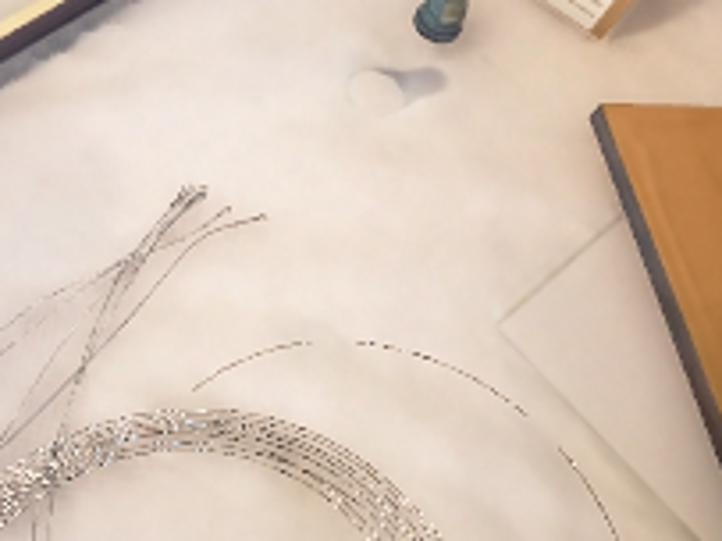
Given the point at (702, 336) and the point at (51, 492), return the one farther from the camera.
=> The point at (702, 336).
I need to know which is nearer the camera, the point at (545, 1) or the point at (716, 436).
=> The point at (716, 436).
How distant is the point at (716, 436) from the point at (232, 411) in millimetres?
=> 207 mm.
Is the point at (595, 126) or the point at (232, 411) the nearer one?
=> The point at (232, 411).
How far is the point at (702, 336) located from the point at (595, 126) in millimetres?
=> 120 mm.
What's the spatial distance between the point at (545, 1) and the point at (51, 492) in millimetres?
=> 370 mm.
